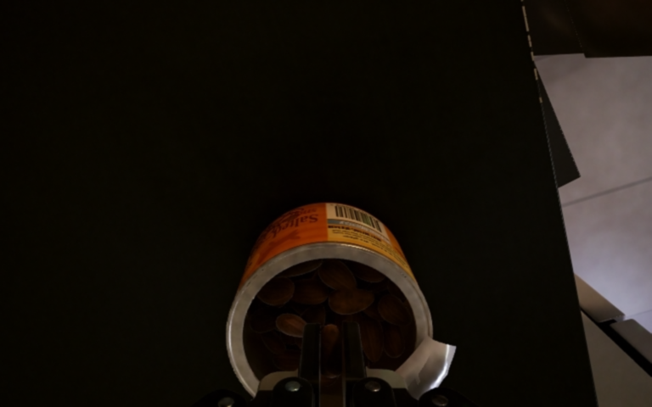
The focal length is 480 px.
- Which is at less depth: the spot at pixel x=601, y=287 or the spot at pixel x=103, y=82?
= spot at pixel x=103, y=82
- What's the camera's distance to the almond at x=344, y=305? [inches]
= 8.6
- depth from camera for the spot at pixel x=519, y=346
[inches]
= 10.6
- Give an estimate of the distance between the almond at x=344, y=305 and the spot at pixel x=70, y=300. [inches]
= 5.9
- Am I right that the spot at pixel x=363, y=227 is closer to the camera than the spot at pixel x=70, y=300, or not?
= yes
